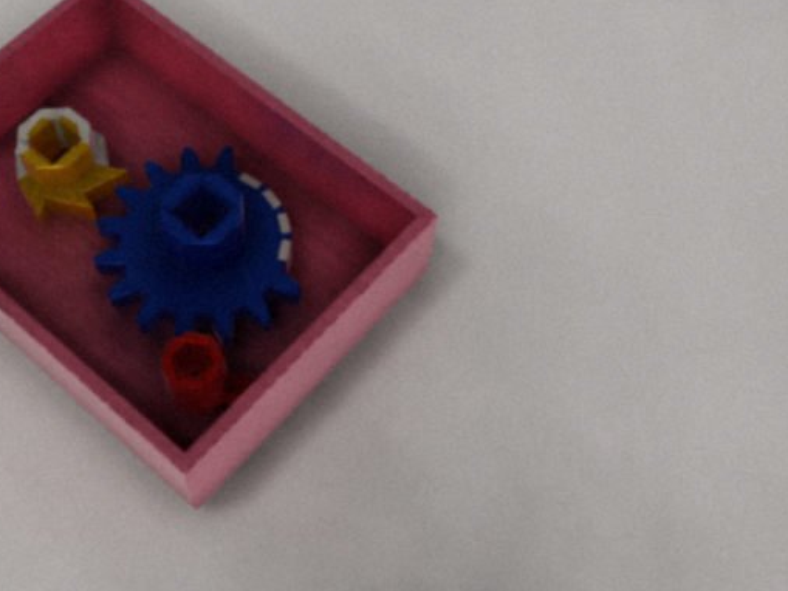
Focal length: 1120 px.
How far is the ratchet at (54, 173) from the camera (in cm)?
25.1
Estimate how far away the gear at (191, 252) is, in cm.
24.6
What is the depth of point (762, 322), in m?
0.245
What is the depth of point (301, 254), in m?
0.248
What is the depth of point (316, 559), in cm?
22.3
